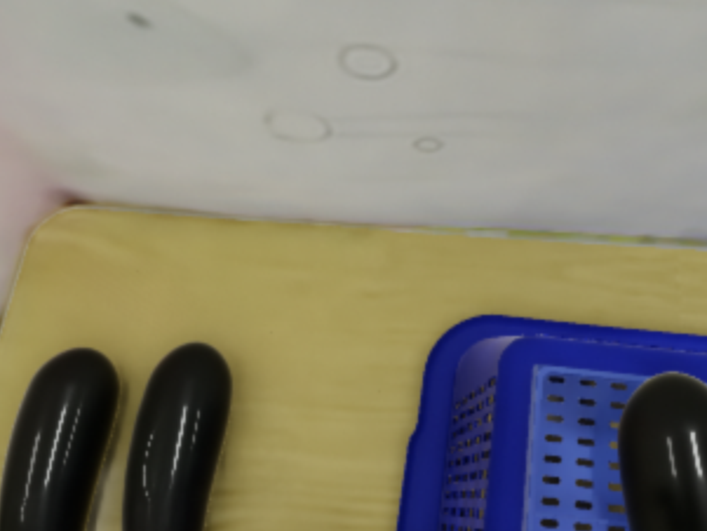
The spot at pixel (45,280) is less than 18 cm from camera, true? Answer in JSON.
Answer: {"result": false}
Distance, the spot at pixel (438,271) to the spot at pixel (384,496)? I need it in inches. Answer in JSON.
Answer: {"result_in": 4.9}
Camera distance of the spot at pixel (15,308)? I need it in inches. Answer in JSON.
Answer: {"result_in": 15.6}
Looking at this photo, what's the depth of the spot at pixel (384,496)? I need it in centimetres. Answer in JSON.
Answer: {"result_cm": 33.1}
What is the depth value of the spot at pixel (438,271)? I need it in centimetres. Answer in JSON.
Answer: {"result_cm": 37.0}
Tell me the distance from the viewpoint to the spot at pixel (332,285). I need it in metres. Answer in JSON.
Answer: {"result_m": 0.376}
